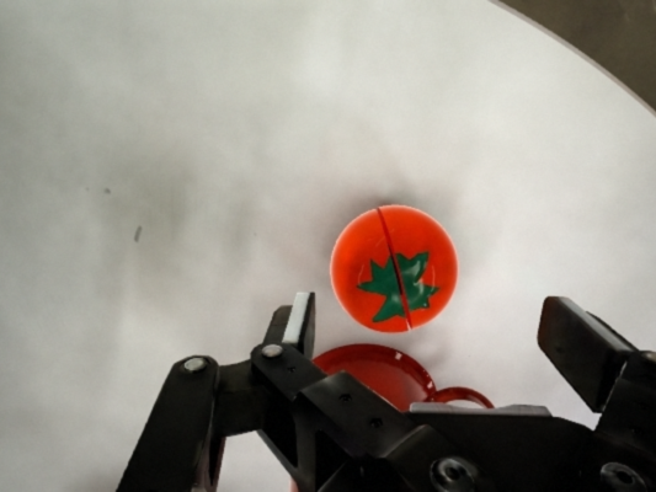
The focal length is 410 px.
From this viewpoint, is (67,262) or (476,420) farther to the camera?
(67,262)

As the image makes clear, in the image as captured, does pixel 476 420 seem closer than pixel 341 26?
Yes

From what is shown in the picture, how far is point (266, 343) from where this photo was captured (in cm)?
11.4

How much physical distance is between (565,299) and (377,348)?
11.1 centimetres

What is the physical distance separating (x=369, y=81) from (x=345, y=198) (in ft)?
0.18

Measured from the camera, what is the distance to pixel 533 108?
19.0 cm

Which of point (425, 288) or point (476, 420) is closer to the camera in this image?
point (476, 420)

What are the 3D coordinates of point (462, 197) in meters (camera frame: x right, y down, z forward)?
(0.067, -0.024, 0.204)

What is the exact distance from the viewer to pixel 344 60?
184 mm

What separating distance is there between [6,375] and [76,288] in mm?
78

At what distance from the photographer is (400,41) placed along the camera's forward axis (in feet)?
0.59

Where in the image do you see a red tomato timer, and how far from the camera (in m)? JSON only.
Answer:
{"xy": [419, 268], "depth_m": 0.169}

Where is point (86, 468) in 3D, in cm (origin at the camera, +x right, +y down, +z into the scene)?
(-15.6, 14.4, 26.8)

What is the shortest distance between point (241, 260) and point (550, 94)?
169 millimetres

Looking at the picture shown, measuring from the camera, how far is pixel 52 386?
24.7 cm

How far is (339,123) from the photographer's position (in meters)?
0.19

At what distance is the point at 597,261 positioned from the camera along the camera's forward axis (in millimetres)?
215

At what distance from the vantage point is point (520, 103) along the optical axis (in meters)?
0.19
